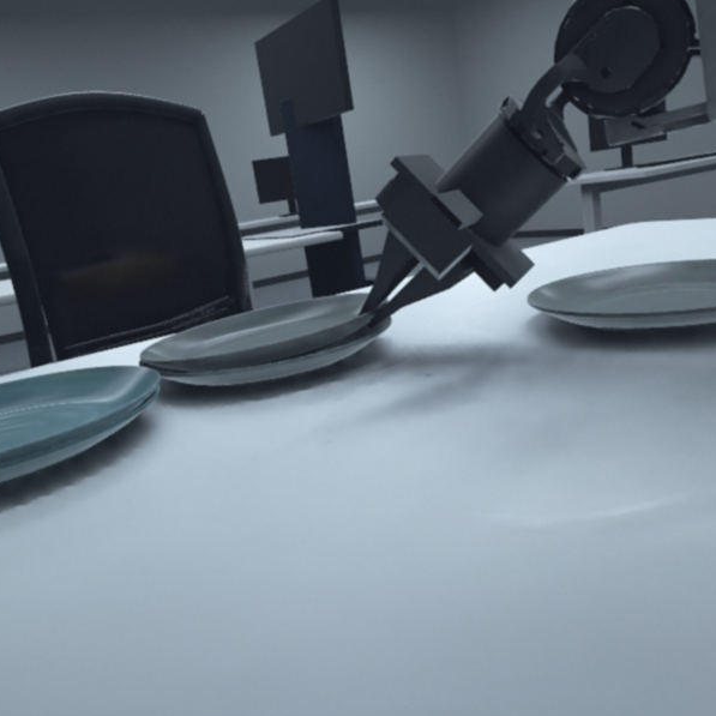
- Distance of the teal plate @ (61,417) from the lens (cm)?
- Looks like 41.7 cm.
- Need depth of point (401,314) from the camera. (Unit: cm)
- Estimated at 62.7 cm.
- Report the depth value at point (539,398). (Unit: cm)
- Depth: 35.0 cm.
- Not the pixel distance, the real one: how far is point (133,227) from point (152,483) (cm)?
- Roughly 97.2 cm.
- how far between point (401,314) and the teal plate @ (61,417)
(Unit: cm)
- Looks like 30.9 cm.
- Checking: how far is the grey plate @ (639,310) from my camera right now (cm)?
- Roughly 48.5 cm.
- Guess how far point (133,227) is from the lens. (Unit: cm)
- The depth is 120.0 cm.
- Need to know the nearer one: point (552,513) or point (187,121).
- point (552,513)
